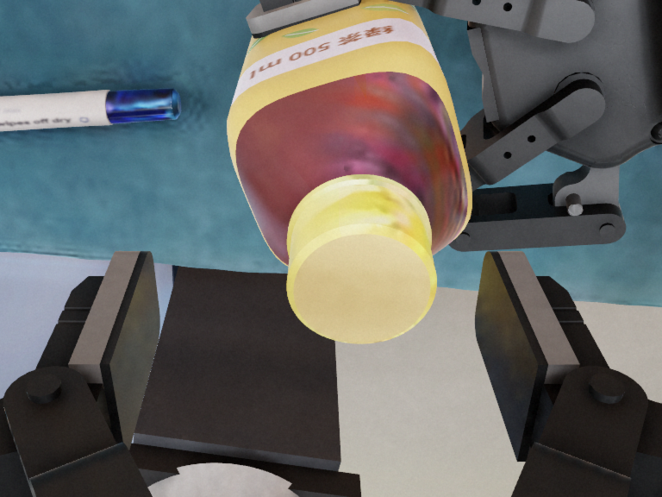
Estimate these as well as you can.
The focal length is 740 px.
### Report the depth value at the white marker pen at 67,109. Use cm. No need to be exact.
35 centimetres

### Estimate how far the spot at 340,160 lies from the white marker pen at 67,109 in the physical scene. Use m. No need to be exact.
0.22 metres

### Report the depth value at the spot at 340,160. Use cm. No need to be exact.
17 centimetres

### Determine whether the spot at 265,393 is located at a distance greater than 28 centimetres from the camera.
yes

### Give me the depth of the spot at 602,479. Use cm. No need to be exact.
9 centimetres

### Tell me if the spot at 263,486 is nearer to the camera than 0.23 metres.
no

